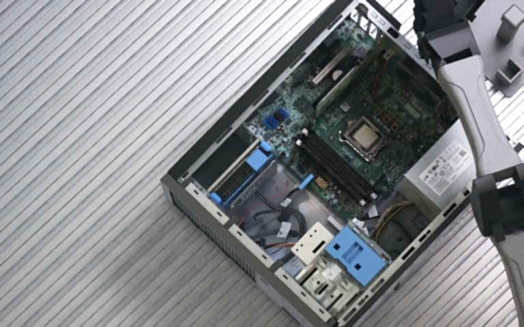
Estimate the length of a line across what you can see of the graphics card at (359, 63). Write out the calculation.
Physical size ≈ 16.2 cm
Edges: (313, 111), (385, 38)
Size in the image = √((385 − 313)² + (111 − 38)²) = 103 px
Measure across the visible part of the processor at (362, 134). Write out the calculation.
Physical size ≈ 3.7 cm
Edges: (356, 128), (373, 143)
Size in the image = √((373 − 356)² + (143 − 128)²) = 23 px
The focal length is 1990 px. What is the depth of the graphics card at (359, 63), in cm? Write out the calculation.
Depth = focal length × physical size ÷ size in the image = 1990 × 16.2 ÷ 103 = 313.0 cm
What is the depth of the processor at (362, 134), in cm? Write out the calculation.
Depth = focal length × physical size ÷ size in the image = 1990 × 3.7 ÷ 23 = 320.1 cm
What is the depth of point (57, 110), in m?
3.209
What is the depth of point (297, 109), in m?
3.185
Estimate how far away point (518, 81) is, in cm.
320.3
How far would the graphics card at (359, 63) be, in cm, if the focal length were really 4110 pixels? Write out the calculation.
Depth = focal length × physical size ÷ size in the image = 4110 × 16.2 ÷ 103 = 646.4 cm
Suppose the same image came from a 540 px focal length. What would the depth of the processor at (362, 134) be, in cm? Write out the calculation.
Depth = focal length × physical size ÷ size in the image = 540 × 3.7 ÷ 23 = 86.9 cm
